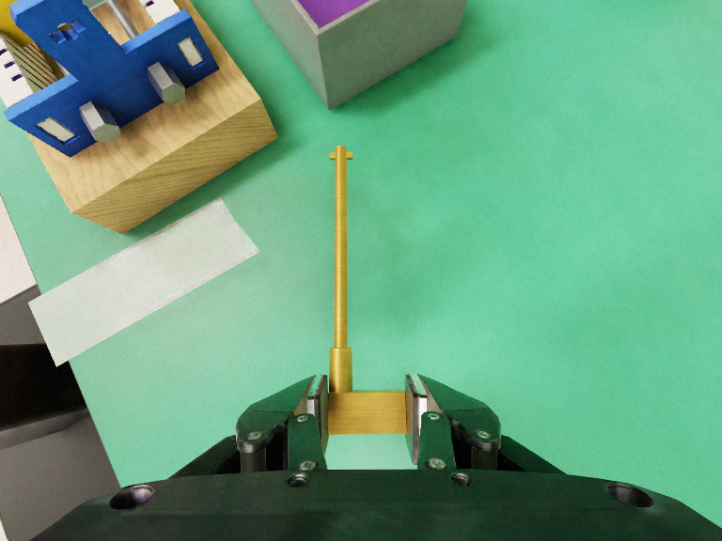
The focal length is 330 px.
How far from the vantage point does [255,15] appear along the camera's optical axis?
25.6 centimetres

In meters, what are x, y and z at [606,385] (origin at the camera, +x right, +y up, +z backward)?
(0.149, -0.070, -0.201)

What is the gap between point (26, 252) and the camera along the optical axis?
0.22 m

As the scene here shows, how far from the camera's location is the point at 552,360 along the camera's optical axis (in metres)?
0.20

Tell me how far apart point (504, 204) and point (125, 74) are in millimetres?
231

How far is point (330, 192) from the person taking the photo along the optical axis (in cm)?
22.7

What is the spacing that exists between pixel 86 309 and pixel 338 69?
0.729 ft

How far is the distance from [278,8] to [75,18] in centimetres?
11.1

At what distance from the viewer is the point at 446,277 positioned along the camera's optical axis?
215mm

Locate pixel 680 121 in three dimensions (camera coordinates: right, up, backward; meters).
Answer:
(0.225, 0.105, -0.234)

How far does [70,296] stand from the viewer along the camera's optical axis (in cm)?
21.6

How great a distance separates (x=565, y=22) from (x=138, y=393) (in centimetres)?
39.5

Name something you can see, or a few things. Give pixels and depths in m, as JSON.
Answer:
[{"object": "yellow l-shaped rod", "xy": [353, 409], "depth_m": 0.135}, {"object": "plate", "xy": [132, 88], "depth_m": 0.179}]

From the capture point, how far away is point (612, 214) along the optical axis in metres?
0.22

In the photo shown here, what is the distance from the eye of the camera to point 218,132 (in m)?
0.20

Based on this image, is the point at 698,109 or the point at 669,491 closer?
the point at 669,491

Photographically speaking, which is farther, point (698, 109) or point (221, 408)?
point (698, 109)
